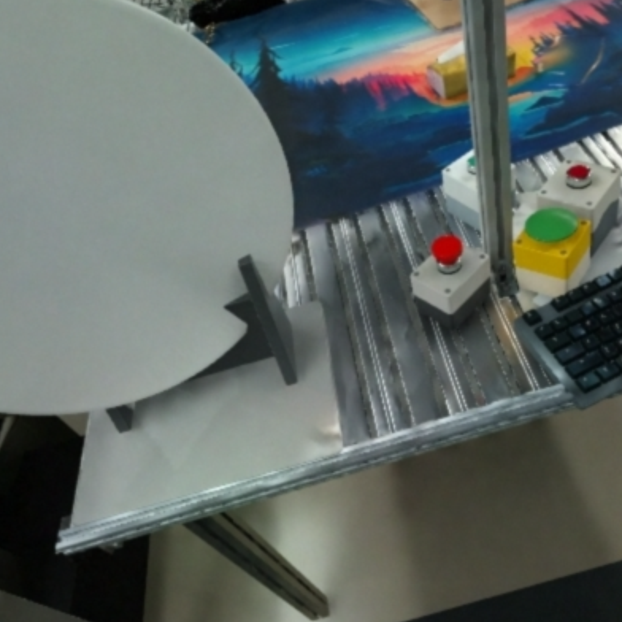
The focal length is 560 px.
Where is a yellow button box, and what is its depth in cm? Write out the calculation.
Location: (549, 268)
Edge pixels: (551, 208), (551, 296)
Size in the image = 296 - 208 = 88 px
True size ~ 10.2 cm
Distance = focal length * true size / size in the image = 560 * 10.2 / 88 = 64.9 cm
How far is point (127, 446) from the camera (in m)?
0.632
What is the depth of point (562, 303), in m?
0.624
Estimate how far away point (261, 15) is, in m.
1.350
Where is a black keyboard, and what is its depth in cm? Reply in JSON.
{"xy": [600, 318], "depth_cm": 60.7}
